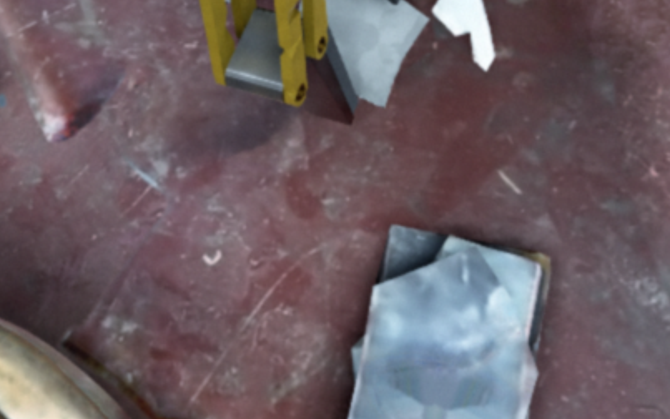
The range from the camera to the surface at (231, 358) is 317mm.
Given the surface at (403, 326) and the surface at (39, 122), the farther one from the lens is the surface at (39, 122).
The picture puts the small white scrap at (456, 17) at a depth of 343mm.
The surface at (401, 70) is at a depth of 342mm.
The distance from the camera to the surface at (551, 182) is 311mm.
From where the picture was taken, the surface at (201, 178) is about 347mm away.
